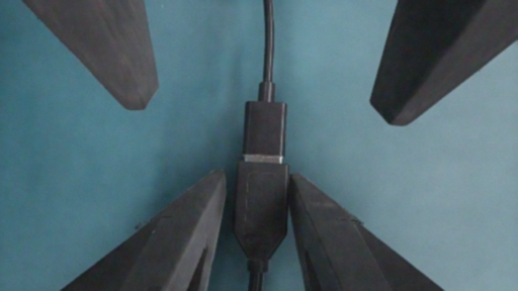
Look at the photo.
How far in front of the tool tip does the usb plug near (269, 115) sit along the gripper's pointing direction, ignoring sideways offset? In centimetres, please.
1.5 centimetres
